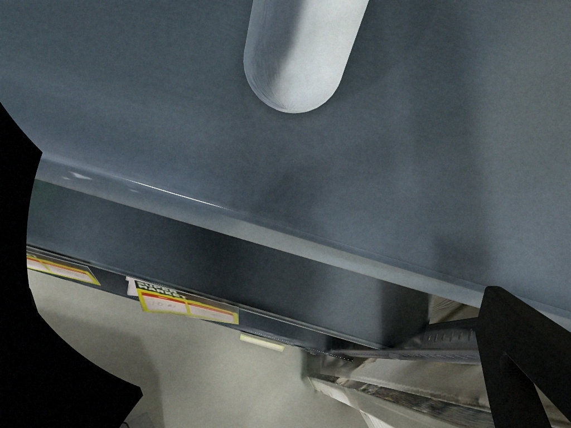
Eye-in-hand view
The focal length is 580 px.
The direct distance between the price card at [152, 304] and the surface at [297, 38] works out to 0.476 m.
For the surface at [506, 377] versus the price card at [152, 304], closer to the camera is the surface at [506, 377].
distance from the surface at [527, 348] to the surface at [298, 73] is roughly 0.092 m
Out of the surface at [337, 7] and the surface at [567, 390], closest to the camera is the surface at [567, 390].
When the surface at [527, 348] and the surface at [297, 1] are compared by distance to the camera, the closer is the surface at [527, 348].
